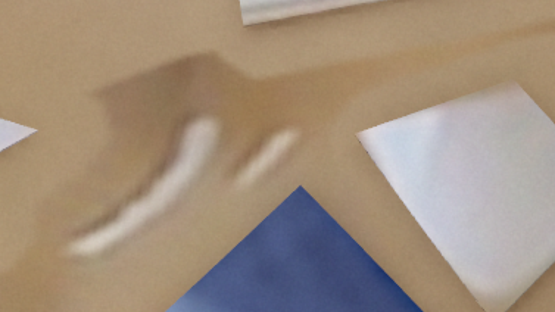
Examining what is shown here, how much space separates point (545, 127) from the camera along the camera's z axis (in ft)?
2.202

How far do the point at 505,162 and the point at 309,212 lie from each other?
1.80 inches

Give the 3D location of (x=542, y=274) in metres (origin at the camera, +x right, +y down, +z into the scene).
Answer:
(0.059, 0.026, 0.655)

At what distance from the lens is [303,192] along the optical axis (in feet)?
2.188

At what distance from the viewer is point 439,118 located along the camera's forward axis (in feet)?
2.210

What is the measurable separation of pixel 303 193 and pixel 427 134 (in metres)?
0.032

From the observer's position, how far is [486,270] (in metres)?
0.655

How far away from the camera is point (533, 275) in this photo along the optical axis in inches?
25.74

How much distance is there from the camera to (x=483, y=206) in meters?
0.662

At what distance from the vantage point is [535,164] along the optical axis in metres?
0.667

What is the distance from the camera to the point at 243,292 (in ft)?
2.151

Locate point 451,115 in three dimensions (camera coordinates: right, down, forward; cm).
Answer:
(4.0, -0.9, 67.4)

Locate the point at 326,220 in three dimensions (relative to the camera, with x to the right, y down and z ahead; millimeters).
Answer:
(11, 14, 663)

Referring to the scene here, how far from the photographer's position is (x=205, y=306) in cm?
65.5
